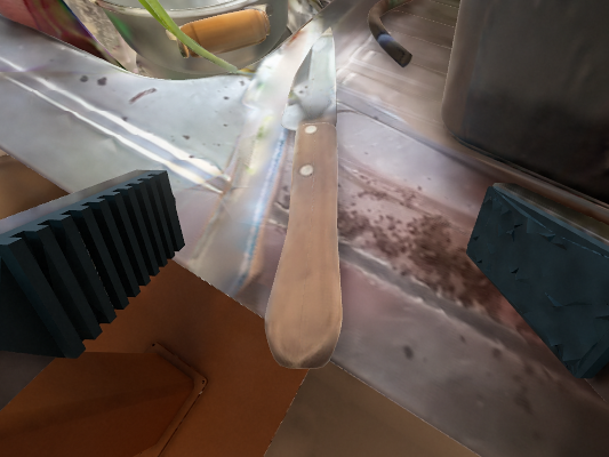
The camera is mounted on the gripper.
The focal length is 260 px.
Prompt: From where this photo was taken, how far away is the wooden handled kitchen knife at pixel x=304, y=281?
1. 9.8cm 2. 19.0cm 3. 5.0cm
Response: 1

Prompt: From where this photo was taken, how far away is the point at x=513, y=201?
1. 2.7cm 2. 12.4cm 3. 26.6cm 4. 5.8cm
Response: 4

Prompt: From where this photo was taken, how far away is the green leafy plant at pixel x=158, y=11?
1. 8.6cm 2. 15.2cm
Response: 2

Prompt: From where this photo was taken, how far away is the dark curved rod at pixel x=397, y=54?
1. 40.6cm 2. 18.6cm 3. 8.5cm
Response: 2

